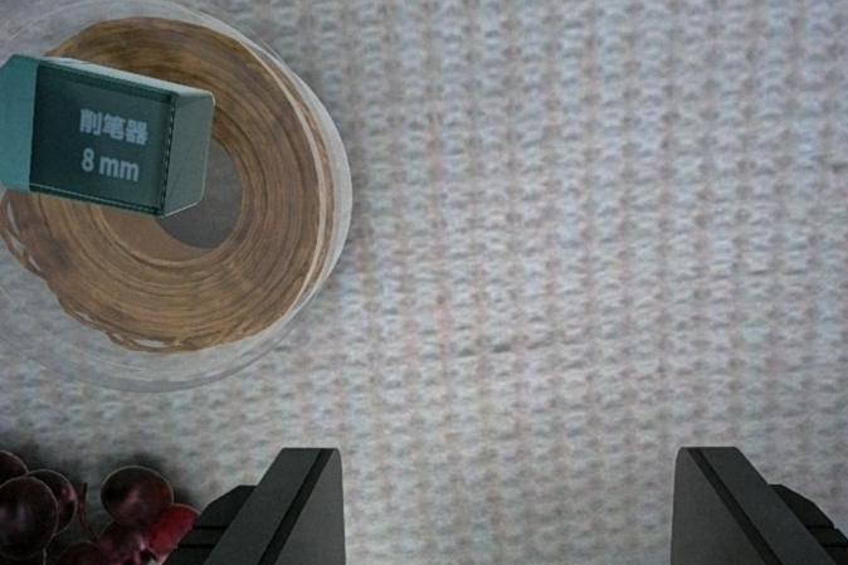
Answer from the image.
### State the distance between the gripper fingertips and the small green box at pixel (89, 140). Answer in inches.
roughly 4.0 inches

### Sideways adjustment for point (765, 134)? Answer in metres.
0.079 metres to the right

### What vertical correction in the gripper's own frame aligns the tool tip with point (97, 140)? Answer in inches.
1.9 inches up

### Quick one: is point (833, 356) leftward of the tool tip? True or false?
false

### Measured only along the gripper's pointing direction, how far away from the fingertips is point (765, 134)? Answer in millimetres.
roughly 140 millimetres

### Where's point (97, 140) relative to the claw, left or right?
left

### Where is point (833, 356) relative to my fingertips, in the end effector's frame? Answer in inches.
4.2 inches to the right; 0.7 inches down; 5.7 inches forward

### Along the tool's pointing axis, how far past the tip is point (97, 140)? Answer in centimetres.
roughly 5.0 centimetres

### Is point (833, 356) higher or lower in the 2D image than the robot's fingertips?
higher

